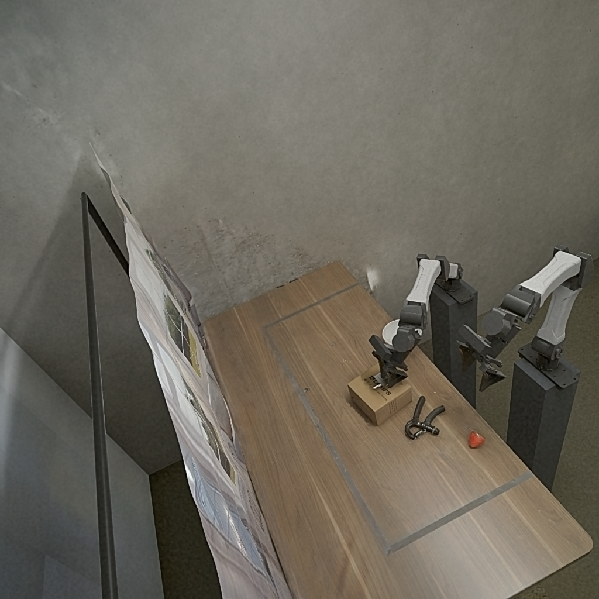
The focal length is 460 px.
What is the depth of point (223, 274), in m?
2.071
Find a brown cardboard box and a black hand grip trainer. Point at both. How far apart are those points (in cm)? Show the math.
Brown cardboard box: at (374, 399), depth ≈ 150.0 cm
Black hand grip trainer: at (422, 426), depth ≈ 146.1 cm
Gap in the image plane ≈ 16.5 cm
Depth gap = 150.0 - 146.1 = 3.9 cm
Distance = sqrt(gap in the image plane^2 + depth gap^2) = sqrt(16.5^2 + 3.9^2) = 17.0 cm
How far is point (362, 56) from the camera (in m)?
1.761
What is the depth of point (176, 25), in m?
1.485
